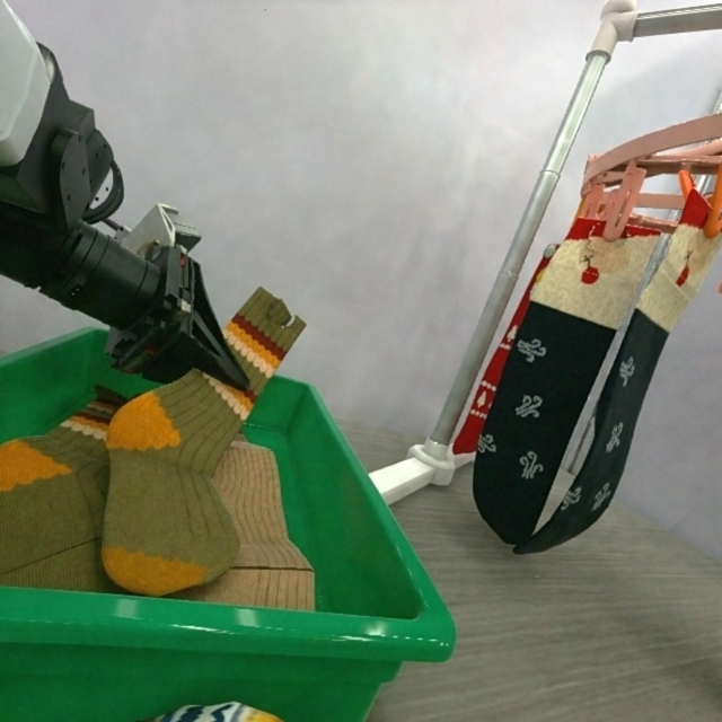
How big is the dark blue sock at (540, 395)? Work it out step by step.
Actual size ≈ 27.3 cm
Endpoints: (486, 523), (606, 241)
Apparent size = √((606 − 486)² + (523 − 241)²) = 306 px
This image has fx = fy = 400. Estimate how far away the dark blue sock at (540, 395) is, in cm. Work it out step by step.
Distance = focal length × actual size ÷ apparent size = 400 × 27.3 ÷ 306 = 35.7 cm
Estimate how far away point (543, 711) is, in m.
0.210
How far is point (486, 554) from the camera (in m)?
0.354
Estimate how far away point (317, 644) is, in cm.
12.8
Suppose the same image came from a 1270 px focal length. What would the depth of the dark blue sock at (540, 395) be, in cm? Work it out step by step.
Distance = focal length × actual size ÷ apparent size = 1270 × 27.3 ÷ 306 = 113.3 cm
